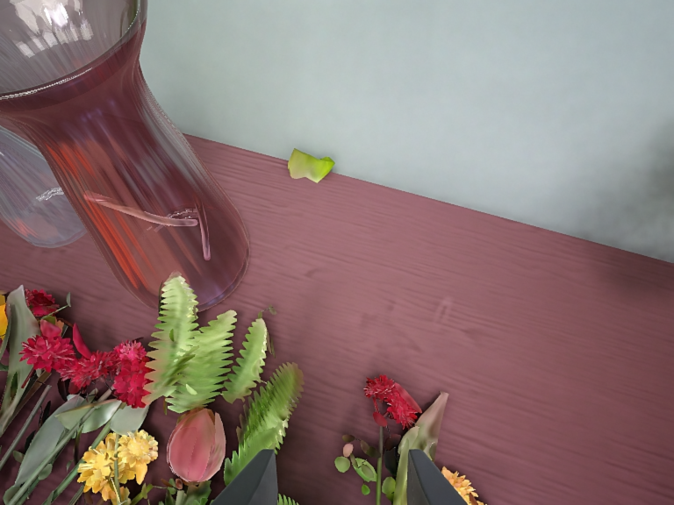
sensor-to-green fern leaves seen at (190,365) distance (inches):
12.0
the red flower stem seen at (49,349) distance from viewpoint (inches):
11.0
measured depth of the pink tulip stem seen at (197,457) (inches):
10.4
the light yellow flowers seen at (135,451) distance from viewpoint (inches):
10.9
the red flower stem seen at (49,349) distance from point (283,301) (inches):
6.2
